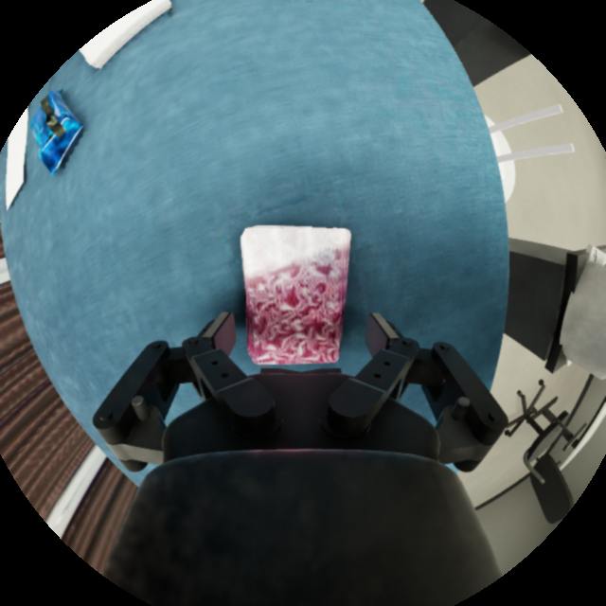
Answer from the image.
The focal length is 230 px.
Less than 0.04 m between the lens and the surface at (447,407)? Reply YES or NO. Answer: NO
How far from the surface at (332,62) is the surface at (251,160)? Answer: 0.099 m
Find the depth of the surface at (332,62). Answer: 0.101 m
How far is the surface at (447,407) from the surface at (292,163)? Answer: 0.152 m
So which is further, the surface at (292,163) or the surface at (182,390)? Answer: the surface at (182,390)
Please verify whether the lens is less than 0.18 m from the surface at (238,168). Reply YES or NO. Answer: YES
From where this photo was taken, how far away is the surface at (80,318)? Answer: 0.158 m
